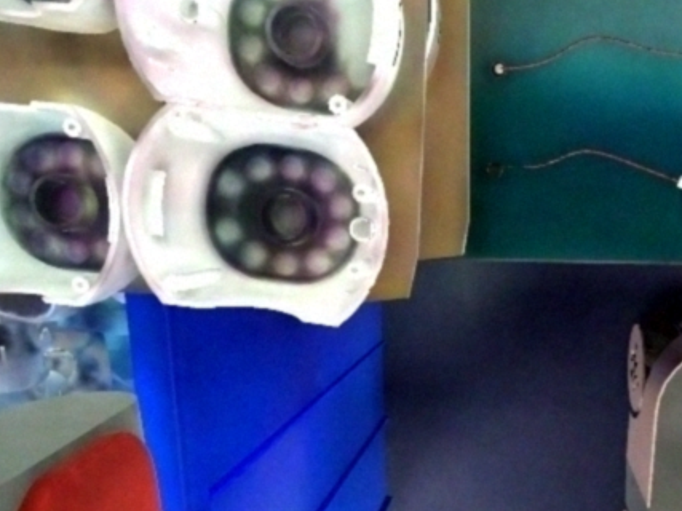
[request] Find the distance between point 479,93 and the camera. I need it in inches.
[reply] Looks like 11.2 inches.
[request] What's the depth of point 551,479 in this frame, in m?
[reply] 1.037 meters from the camera.
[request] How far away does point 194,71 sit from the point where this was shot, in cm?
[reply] 24.5 centimeters or so.
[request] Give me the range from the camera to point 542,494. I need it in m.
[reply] 1.043 meters.
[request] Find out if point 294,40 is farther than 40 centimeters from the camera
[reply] no
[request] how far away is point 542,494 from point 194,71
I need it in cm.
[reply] They're about 100.6 centimeters apart.
